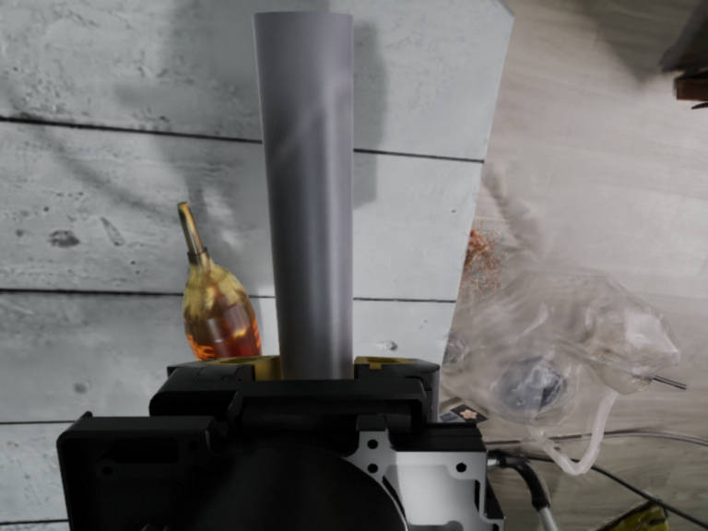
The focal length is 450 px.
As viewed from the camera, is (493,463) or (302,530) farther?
(493,463)

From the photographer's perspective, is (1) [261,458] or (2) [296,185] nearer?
(1) [261,458]

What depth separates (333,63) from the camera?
0.129 meters

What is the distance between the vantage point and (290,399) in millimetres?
113

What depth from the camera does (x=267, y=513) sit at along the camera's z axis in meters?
0.081

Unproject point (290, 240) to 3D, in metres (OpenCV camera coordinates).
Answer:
(-0.021, -0.008, 0.149)

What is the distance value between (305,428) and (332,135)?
0.083 meters

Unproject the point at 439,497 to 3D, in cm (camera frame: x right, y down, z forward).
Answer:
(2.0, 5.5, 10.9)

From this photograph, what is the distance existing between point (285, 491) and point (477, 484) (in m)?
0.047

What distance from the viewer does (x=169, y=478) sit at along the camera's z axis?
107mm

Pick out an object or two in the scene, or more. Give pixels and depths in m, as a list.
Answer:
- grey pipe (301, 120): 0.132 m
- clear plastic bag (533, 327): 0.601 m

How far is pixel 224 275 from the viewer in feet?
0.838

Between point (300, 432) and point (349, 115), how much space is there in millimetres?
93

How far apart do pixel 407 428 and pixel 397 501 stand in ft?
0.055

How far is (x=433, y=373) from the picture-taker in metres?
0.136

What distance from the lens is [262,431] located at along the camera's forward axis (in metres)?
0.107

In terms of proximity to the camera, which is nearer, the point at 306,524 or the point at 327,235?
the point at 306,524

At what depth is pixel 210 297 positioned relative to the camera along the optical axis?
9.76 inches
